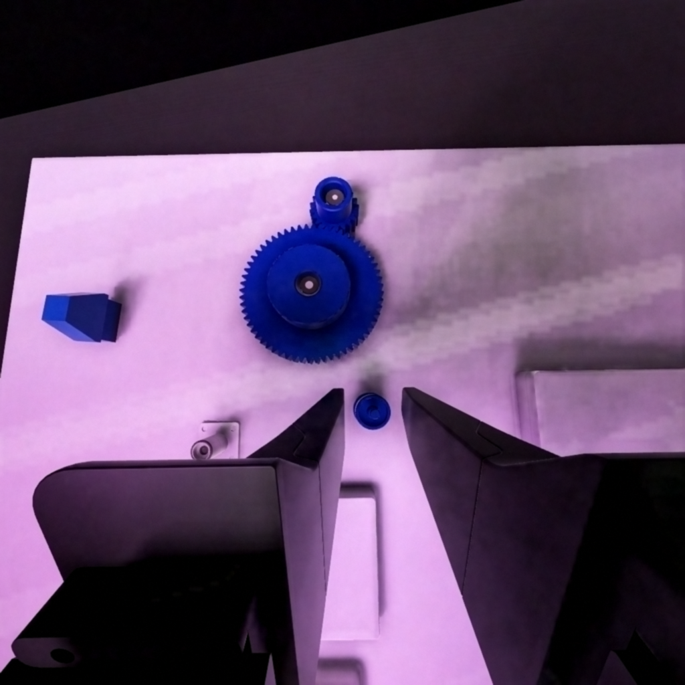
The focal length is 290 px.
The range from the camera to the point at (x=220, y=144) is 15.3 cm.
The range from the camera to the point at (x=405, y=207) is 14.0 cm.
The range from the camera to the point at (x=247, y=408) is 12.8 cm.
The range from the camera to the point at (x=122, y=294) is 13.6 cm.
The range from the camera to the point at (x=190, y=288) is 13.6 cm.
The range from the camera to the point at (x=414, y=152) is 14.4 cm.
